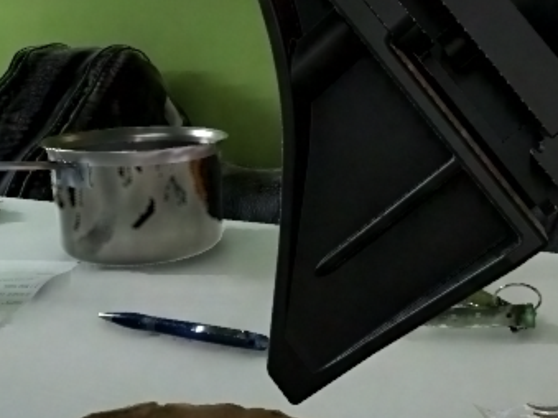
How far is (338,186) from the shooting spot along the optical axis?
16.2 centimetres

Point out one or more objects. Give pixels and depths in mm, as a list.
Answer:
- silver metal pot (112, 190): 590 mm
- blue pen (234, 339): 440 mm

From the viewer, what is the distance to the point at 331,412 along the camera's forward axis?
36.4cm

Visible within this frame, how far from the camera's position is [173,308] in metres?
0.52

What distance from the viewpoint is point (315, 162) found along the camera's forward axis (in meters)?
0.16

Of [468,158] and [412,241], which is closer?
[468,158]

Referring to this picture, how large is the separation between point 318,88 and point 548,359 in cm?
32.4

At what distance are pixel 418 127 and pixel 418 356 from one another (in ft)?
0.98

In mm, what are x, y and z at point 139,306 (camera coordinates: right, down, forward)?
(-105, 74, 523)

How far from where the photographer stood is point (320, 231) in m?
0.17

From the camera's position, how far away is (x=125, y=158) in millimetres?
583

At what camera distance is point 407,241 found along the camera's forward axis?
0.518 ft

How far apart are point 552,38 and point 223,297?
0.42 m

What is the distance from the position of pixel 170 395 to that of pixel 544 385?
21.3 cm

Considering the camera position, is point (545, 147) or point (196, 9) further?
point (196, 9)

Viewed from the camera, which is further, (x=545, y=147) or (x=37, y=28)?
(x=37, y=28)

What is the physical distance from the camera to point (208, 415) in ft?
0.90

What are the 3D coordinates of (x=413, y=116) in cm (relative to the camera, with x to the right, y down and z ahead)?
(3.1, -2.1, 15.3)
